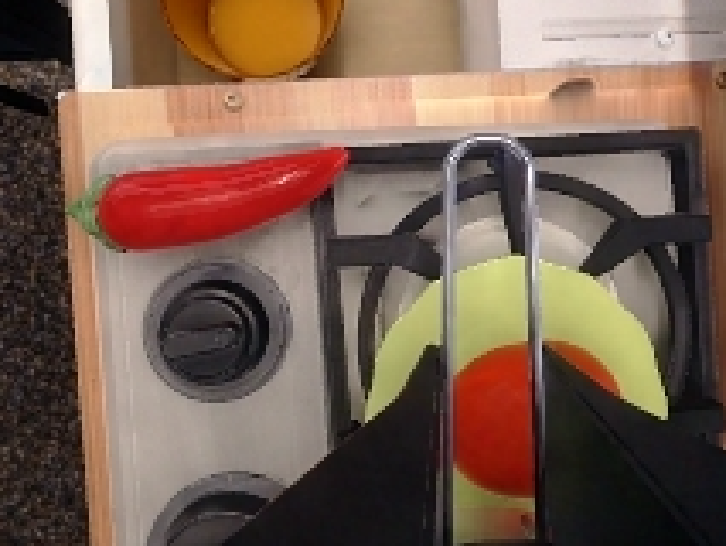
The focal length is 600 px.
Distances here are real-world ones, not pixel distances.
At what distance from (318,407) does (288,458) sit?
2.0cm

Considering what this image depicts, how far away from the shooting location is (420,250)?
7.53 inches

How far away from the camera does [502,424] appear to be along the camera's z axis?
16.4cm

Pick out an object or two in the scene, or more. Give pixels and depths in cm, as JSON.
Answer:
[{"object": "red pepper", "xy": [110, 206], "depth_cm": 18.7}, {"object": "stove knob", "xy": [192, 332], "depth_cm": 19.2}]

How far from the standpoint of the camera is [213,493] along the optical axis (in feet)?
0.713

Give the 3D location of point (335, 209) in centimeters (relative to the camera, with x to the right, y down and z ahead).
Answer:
(-0.7, -2.4, 20.9)

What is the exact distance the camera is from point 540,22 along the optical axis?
212mm

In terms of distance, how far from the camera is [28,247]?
0.762 m

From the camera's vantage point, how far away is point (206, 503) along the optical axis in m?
0.213

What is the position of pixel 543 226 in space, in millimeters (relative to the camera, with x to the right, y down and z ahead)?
(67, -18, 206)

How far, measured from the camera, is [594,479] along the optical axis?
79mm

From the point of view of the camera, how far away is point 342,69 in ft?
1.000
